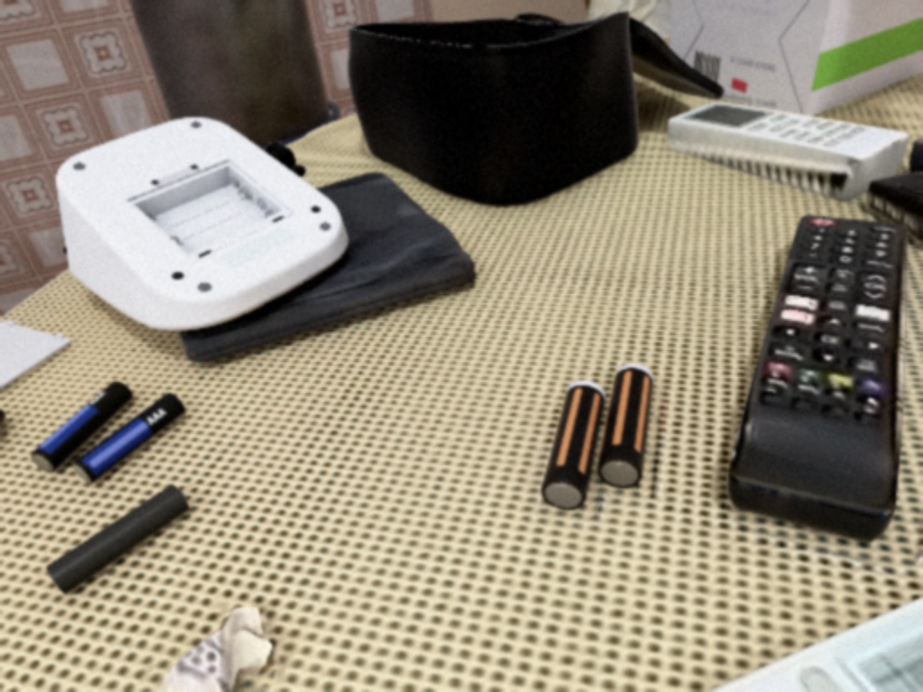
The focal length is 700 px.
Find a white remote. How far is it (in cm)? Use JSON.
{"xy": [826, 143], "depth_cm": 36.9}
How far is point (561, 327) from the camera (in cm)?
30.3
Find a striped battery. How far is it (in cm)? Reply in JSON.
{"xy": [615, 442], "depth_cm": 22.4}
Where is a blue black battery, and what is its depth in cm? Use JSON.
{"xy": [73, 433], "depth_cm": 26.7}
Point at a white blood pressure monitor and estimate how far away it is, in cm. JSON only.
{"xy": [202, 227], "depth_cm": 33.4}
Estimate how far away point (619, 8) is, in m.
0.736
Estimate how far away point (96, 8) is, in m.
1.705
